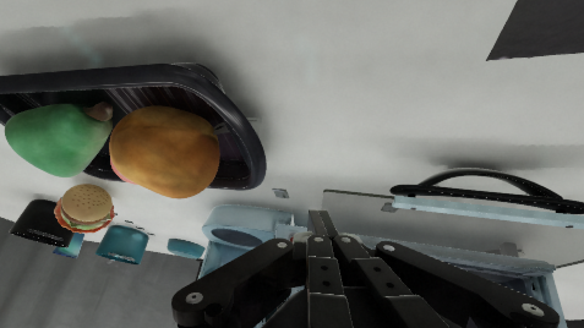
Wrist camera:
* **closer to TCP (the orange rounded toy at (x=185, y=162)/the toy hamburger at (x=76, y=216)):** The orange rounded toy.
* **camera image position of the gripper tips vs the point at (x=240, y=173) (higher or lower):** Lower.
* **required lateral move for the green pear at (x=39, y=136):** Left.
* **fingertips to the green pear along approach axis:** 62 mm.
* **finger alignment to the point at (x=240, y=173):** Left 64 mm and up 6 mm.
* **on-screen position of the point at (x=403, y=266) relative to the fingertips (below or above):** Below.
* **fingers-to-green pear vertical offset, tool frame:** Up 49 mm.
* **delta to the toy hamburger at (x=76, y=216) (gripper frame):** Left 331 mm, down 88 mm and forward 205 mm.
